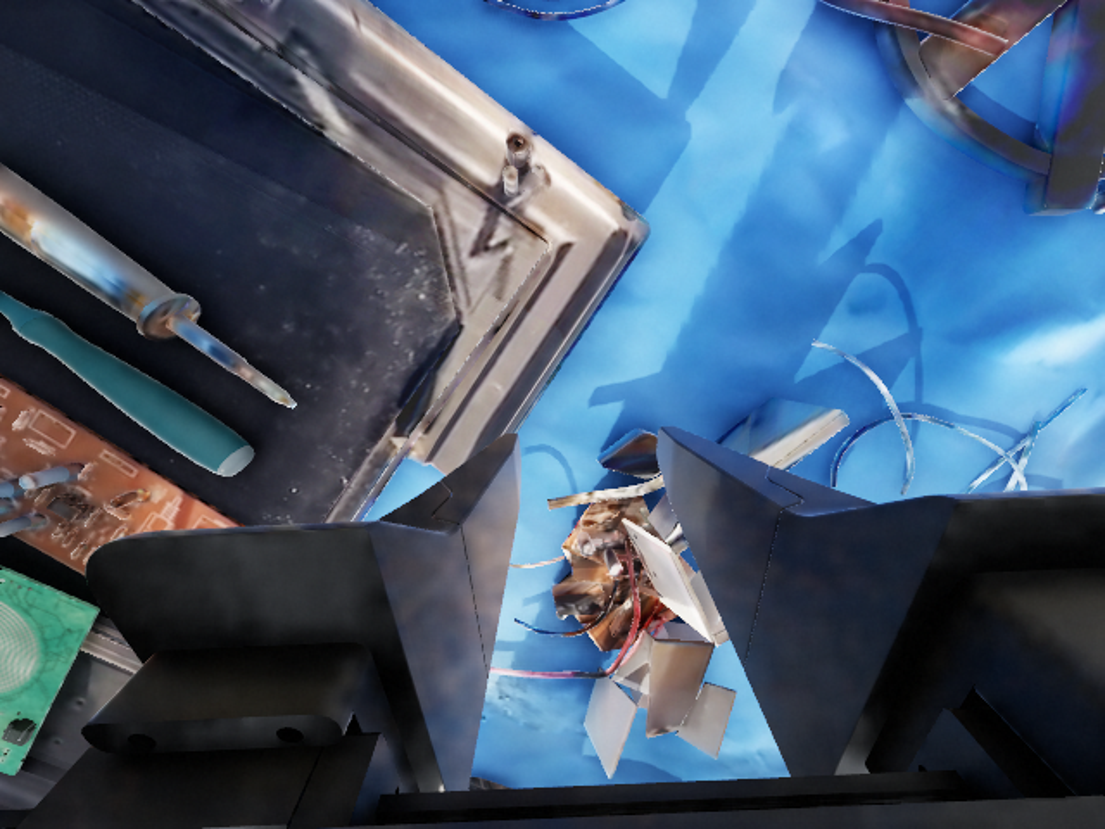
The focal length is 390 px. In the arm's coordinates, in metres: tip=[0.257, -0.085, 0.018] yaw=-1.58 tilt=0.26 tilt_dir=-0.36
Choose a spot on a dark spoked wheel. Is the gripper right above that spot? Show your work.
Dark spoked wheel: pixel (1078, 121)
Spot straight below the gripper: (562, 412)
Gap right in the picture ≈ 0.225 m
Gap up in the picture ≈ 0.112 m
Picture right, in the arm's axes = (cos(yaw), sin(yaw)) = (cos(-1.58), sin(-1.58)) = (-0.009, -1.000)
Picture up, in the arm's axes = (-sin(yaw), cos(yaw)) = (1.000, -0.009)
Move = gap right · picture right + gap up · picture up = 0.225 · (-0.009, -1.000) + 0.112 · (1.000, -0.009) = (0.110, -0.226) m
Target = tip + move = (0.257, -0.085) + (0.110, -0.226) = (0.367, -0.311) m
Length of the move = √(0.110² + (-0.226)²) = 0.251 m
Lined up (within 0.02 m)? 0.251 ≥ 0.02, so no
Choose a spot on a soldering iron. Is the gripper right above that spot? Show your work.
Soldering iron: pixel (85, 259)
Spot straight below the gripper: (562, 412)
Gap right in the picture ≈ -0.157 m
Gap up in the picture ≈ 0.065 m
Picture right, in the arm's axes = (cos(yaw), sin(yaw)) = (cos(-1.58), sin(-1.58)) = (-0.009, -1.000)
Picture up, in the arm's axes = (-sin(yaw), cos(yaw)) = (1.000, -0.009)
Move = gap right · picture right + gap up · picture up = -0.157 · (-0.009, -1.000) + 0.065 · (1.000, -0.009) = (0.066, 0.156) m
Target = tip + move = (0.257, -0.085) + (0.066, 0.156) = (0.323, 0.071) m
Length of the move = √(0.066² + 0.156²) = 0.169 m
Lined up (within 0.02 m)? 0.169 ≥ 0.02, so no
